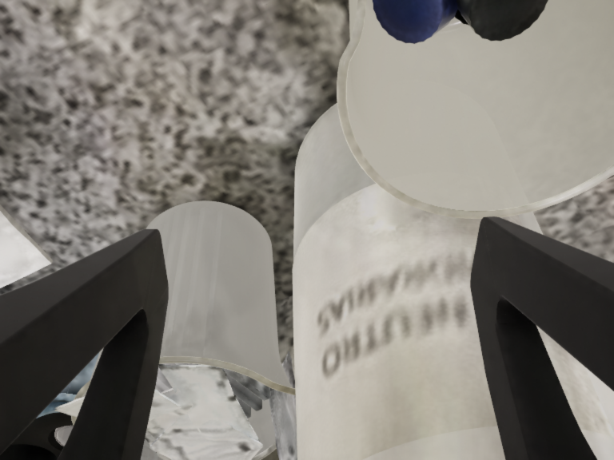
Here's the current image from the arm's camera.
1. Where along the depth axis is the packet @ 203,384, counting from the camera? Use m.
0.215 m
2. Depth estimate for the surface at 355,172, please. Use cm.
19.9 cm
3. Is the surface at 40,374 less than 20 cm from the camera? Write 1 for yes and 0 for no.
1
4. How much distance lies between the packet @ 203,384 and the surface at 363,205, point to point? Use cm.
8.5 cm
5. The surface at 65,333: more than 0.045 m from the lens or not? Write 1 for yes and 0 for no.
1
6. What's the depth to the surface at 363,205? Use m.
0.186 m
